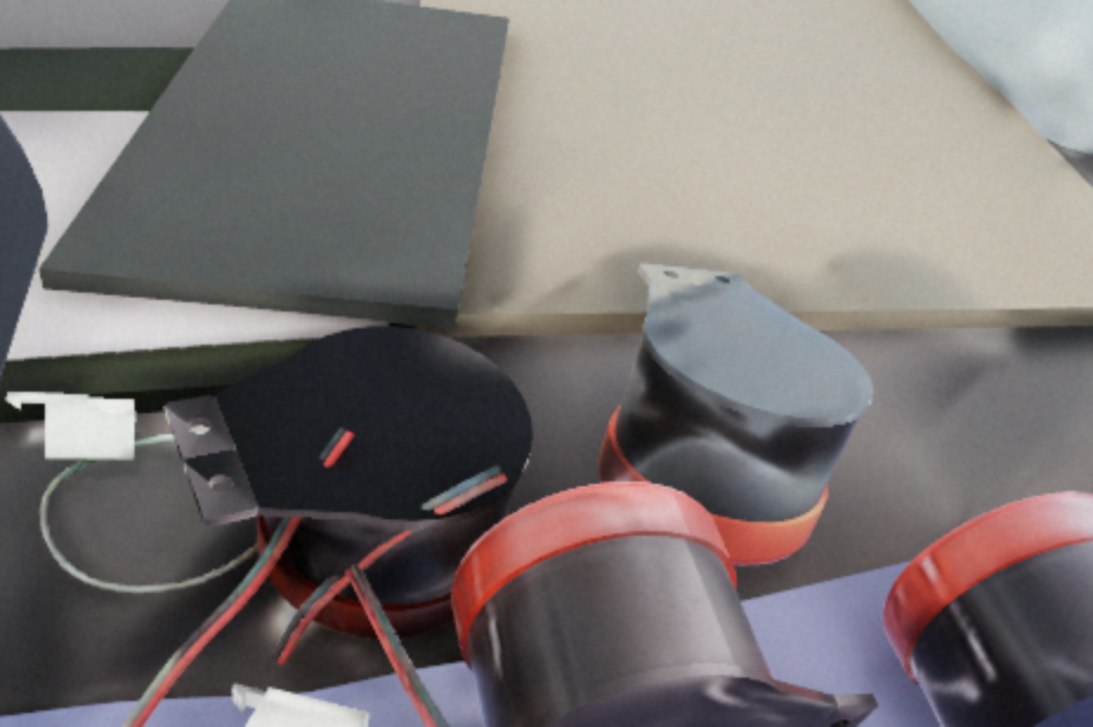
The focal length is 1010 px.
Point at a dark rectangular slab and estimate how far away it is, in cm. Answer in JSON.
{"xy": [336, 180], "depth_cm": 28.5}
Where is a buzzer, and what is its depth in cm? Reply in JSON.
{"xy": [603, 572], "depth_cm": 16.3}
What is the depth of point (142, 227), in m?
0.255
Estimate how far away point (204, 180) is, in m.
0.274
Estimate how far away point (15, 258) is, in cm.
8.6
